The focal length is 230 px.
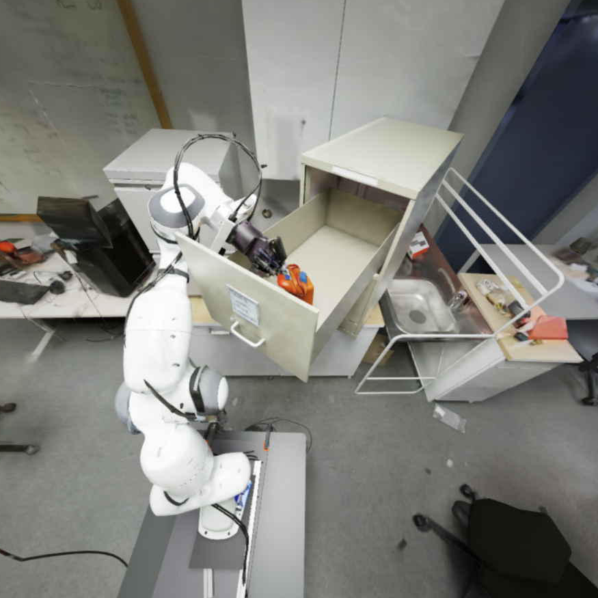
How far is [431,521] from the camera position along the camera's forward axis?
131.0 centimetres

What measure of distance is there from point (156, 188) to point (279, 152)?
666 millimetres

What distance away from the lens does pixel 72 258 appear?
1297 millimetres

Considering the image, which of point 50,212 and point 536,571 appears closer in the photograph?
point 536,571

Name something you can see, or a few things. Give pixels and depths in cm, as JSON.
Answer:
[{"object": "black box", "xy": [80, 220], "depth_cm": 115.7}, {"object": "keyboard", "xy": [22, 296], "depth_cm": 151.6}]

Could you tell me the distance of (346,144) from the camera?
0.814 meters

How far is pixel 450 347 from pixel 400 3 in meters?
1.805

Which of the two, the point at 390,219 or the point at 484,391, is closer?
the point at 390,219

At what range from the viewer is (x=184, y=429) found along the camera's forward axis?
0.469 metres

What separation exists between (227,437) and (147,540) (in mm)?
388

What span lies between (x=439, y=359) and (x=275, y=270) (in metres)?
1.728

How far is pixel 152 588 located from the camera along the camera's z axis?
74.1 cm

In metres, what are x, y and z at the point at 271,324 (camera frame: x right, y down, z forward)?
(-0.056, 0.056, 0.479)

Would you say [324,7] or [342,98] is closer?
[324,7]

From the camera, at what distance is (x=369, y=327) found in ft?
4.160

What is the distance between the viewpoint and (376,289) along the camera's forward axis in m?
0.885

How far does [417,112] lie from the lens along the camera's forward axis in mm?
1110

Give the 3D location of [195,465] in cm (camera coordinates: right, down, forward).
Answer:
(-21.5, 35.2, 47.6)
